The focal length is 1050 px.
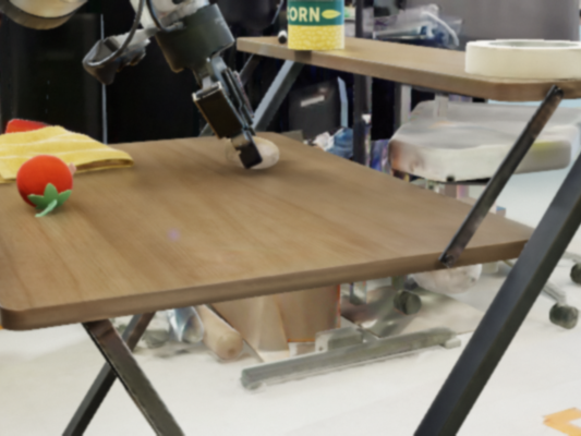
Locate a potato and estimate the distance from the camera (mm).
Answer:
(267, 155), 1137 mm

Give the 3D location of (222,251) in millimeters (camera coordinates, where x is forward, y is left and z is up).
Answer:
(839, 54, -27)

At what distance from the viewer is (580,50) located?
84.5 cm

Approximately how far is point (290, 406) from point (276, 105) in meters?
0.99

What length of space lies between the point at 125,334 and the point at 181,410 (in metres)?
0.83

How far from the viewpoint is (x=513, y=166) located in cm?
83.1

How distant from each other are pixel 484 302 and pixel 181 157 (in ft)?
5.91

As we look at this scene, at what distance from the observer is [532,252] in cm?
84.4

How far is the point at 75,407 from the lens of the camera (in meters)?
2.25

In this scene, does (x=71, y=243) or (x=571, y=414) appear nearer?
(x=71, y=243)

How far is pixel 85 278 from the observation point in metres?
0.77

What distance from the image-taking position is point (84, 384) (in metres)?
2.37

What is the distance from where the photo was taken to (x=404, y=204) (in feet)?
3.24

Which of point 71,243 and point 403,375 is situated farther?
point 403,375

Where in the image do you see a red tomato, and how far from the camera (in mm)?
(55, 189), 976 mm

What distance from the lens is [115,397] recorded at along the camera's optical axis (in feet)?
7.54

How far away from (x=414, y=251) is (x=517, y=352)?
1780mm

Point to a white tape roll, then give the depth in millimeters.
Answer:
(495,55), 856 millimeters

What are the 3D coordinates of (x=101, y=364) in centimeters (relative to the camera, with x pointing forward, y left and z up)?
(248.3, 44.6, -34.7)

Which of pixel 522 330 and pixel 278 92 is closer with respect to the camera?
pixel 278 92
